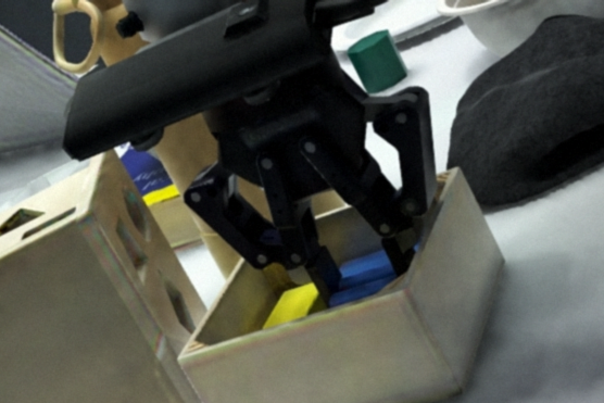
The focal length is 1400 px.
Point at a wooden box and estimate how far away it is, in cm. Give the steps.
Position in the image: (277, 400)
Endpoints: (196, 392), (504, 260)
Span in pixels = √((504 - 196)² + (392 - 260)²) = 335 px
Real span ≈ 18.3 cm
Distance from the camera = focal length × real span / span in pixels = 1400 × 18.3 / 335 = 76.5 cm
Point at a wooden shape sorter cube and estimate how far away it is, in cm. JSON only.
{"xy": [32, 351], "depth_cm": 74.6}
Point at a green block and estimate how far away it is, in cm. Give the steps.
Position in the image: (387, 65)
Endpoints: (356, 72), (398, 51)
Span in pixels = √((398 - 356)² + (72 - 51)²) = 47 px
Real span ≈ 3.9 cm
Distance from the camera = focal length × real span / span in pixels = 1400 × 3.9 / 47 = 116.2 cm
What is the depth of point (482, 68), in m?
1.090
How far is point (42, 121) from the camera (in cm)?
164.1
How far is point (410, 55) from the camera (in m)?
1.229
